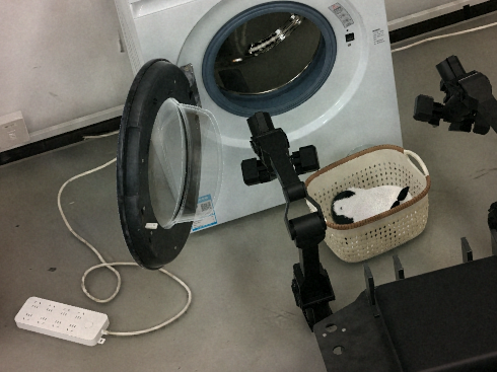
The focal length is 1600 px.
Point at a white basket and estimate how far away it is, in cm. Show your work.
Pixel: (334, 231)
Edge pixels: (355, 153), (393, 248)
Apparent span = √((393 - 355)² + (248 - 153)²) = 102 px
Actual span ≈ 26.3 cm
Distance from the camera = focal length · actual span / apparent span = 1600 · 26.3 / 102 = 412.5 cm
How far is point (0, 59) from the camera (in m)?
4.277
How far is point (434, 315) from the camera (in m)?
3.495
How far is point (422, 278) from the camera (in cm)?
358.4
